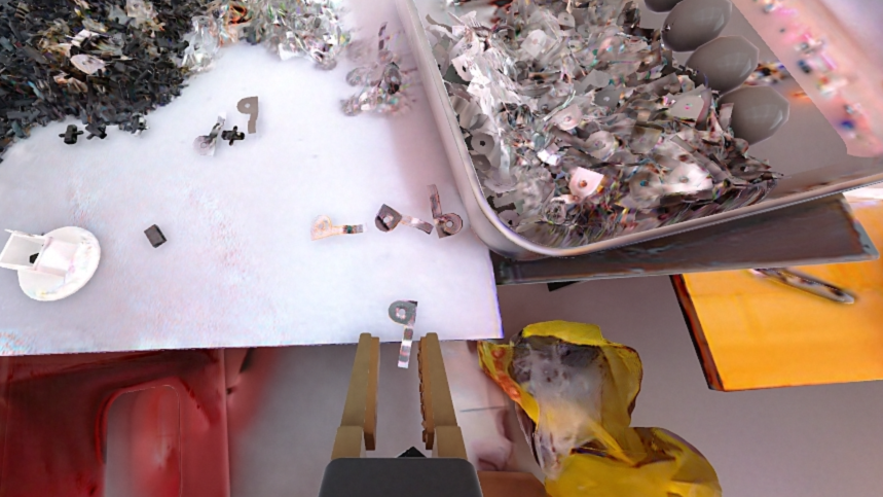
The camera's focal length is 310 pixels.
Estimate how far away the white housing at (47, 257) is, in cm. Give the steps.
Physical size ≈ 3.0 cm
Edge pixels: (46, 233), (50, 300)
Size in pixels = sqrt((50 - 46)^2 + (300 - 233)^2) = 67 px
Distance from the camera = focal length * physical size / size in pixels = 310 * 3.0 / 67 = 13.9 cm
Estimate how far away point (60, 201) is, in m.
0.15
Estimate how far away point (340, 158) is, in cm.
15.6
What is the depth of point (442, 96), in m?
0.11
